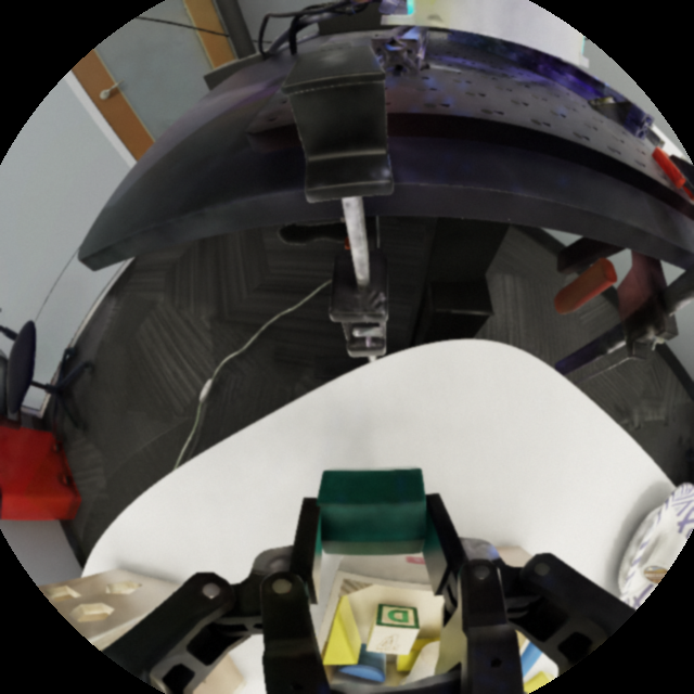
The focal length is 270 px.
Estimate depth: the blue block at pixel (363,650). Use a full sentence.
Seen from the camera, the blue block at pixel (363,650) lies at a depth of 11.1 centimetres.
Range to the chair at pixel (79,367)? Use a full sentence.
The range from the camera to the chair at pixel (79,367) is 104.9 centimetres.
How far away does the dark green block at pixel (367,500) sit from the point where this was shot? Use a full sentence.
The dark green block at pixel (367,500) is at a depth of 8.6 centimetres.
